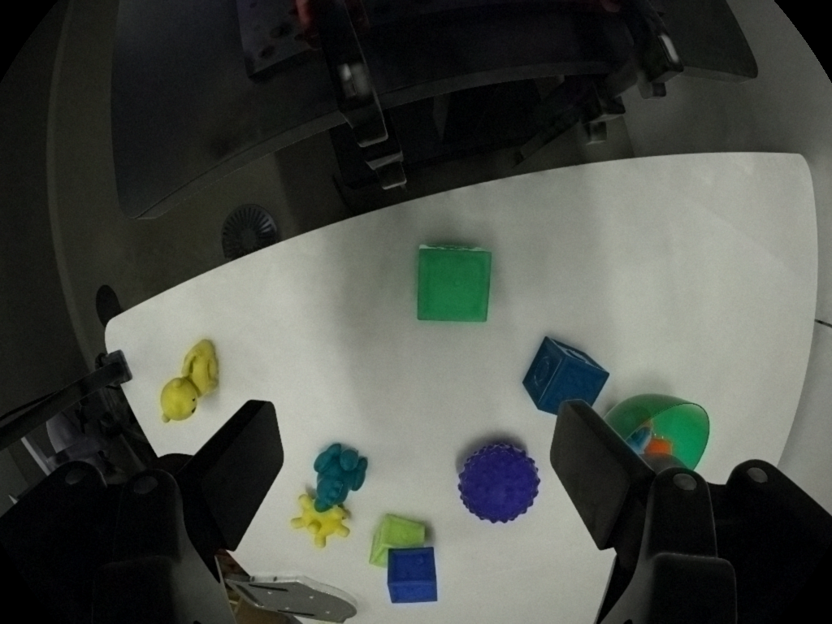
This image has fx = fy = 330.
(1) would the green cube at [464, 279] be more than 4 in across
Return a boolean.
Solution: False
(2) What's the distance to the green cube at [464, 279] from the camera position?
Solution: ~9.5 in.
(3) What distance is the yellow animal toy at [179, 399] from the camera at?
Solution: ~10.2 in.
